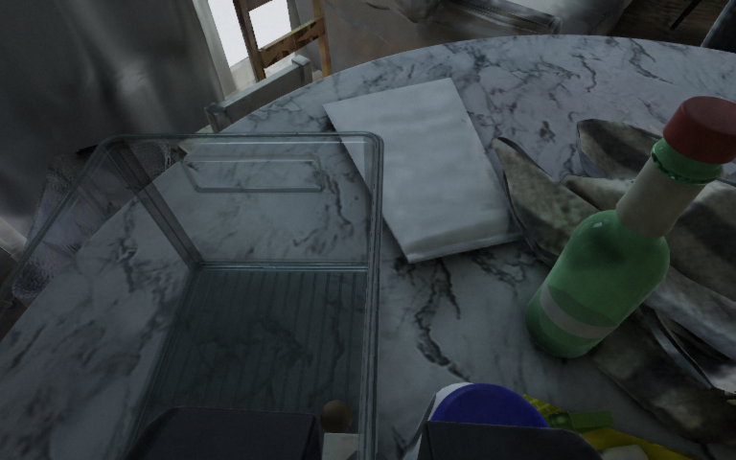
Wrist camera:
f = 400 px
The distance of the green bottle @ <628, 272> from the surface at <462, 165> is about 0.195 metres.
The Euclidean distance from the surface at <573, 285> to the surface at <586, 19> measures 1.492 metres.
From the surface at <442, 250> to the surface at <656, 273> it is 0.142 metres.
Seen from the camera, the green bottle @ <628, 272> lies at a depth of 0.197 metres.
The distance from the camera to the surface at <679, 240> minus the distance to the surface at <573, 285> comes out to 0.057 metres.
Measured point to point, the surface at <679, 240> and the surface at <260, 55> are 1.082 metres apart.
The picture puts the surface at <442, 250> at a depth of 0.311 metres.
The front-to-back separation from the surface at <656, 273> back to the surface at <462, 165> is 0.172 metres.
